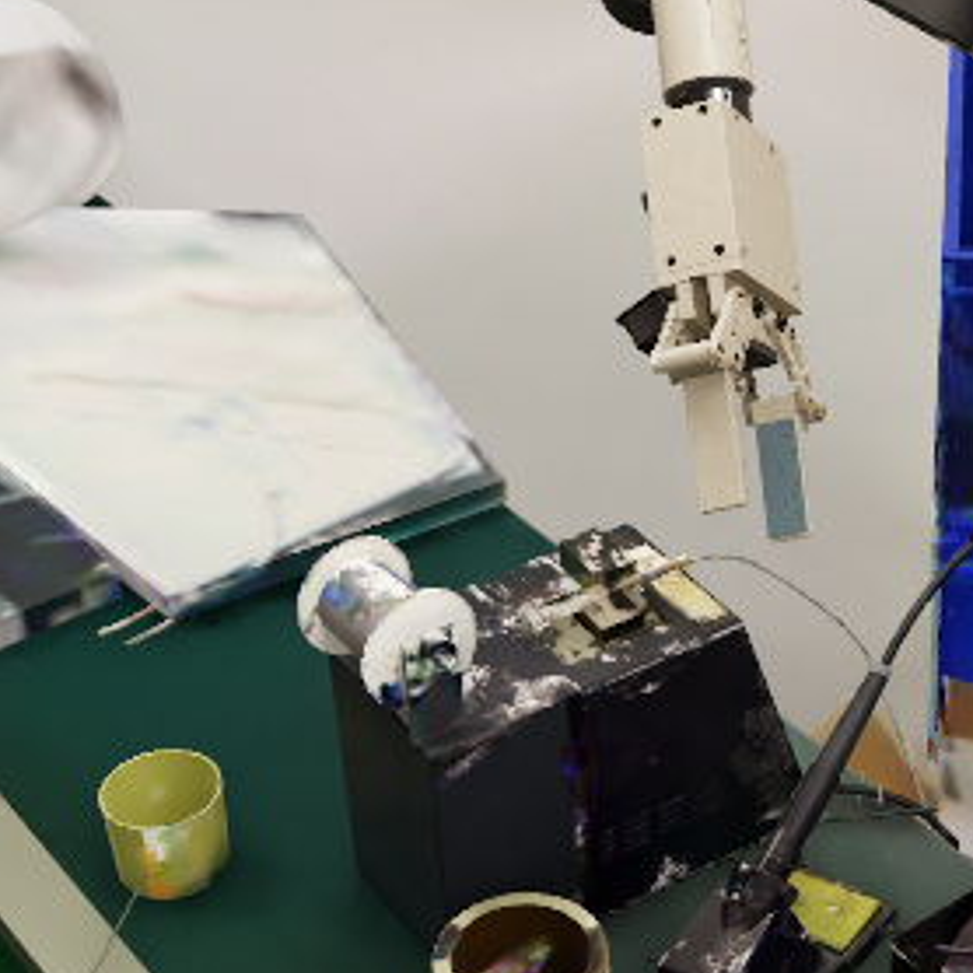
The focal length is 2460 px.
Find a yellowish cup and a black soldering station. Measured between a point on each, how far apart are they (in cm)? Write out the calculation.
Yellowish cup: at (190, 848), depth ≈ 139.6 cm
Black soldering station: at (526, 768), depth ≈ 129.9 cm
Offset across the image ≈ 20.7 cm
Depth offset = 139.6 − 129.9 = 9.7 cm
Distance = √(offset across the image² + depth offset²) = √(20.7² + 9.7²) = 22.9 cm
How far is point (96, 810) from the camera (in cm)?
147.7
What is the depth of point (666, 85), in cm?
113.2
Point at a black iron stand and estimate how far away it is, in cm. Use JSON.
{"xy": [764, 957], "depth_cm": 129.1}
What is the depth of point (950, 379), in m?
2.372
